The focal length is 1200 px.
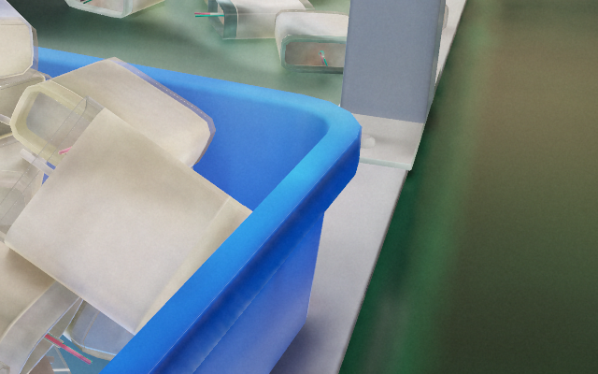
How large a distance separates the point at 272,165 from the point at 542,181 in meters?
0.167

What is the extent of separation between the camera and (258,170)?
379 millimetres

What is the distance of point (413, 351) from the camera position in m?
0.376

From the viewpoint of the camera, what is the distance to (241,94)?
374 millimetres

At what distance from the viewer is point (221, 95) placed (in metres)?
0.376

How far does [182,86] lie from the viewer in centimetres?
38.0

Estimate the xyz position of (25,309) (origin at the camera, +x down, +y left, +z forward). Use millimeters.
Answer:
(29, 64, 281)

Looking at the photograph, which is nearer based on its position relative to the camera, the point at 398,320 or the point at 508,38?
the point at 398,320

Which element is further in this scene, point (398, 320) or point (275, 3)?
point (275, 3)

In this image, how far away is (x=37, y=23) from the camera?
644 millimetres

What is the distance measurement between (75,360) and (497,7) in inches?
18.34

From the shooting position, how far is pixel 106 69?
346 millimetres

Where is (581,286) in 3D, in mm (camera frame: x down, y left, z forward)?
(35, -99, 422)

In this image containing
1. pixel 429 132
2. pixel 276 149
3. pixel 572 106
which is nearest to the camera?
pixel 276 149

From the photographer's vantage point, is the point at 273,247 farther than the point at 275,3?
No

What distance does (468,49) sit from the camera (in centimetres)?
66.1

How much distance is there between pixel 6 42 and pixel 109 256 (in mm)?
78

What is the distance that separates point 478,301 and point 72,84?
162 mm

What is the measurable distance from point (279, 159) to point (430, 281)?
78mm

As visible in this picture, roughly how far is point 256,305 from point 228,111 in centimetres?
8.2

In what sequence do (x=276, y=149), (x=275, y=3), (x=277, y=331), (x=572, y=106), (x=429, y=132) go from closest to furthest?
(x=277, y=331)
(x=276, y=149)
(x=429, y=132)
(x=572, y=106)
(x=275, y=3)

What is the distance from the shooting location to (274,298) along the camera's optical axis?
332mm

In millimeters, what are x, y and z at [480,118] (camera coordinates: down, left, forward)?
(-32, -86, 565)
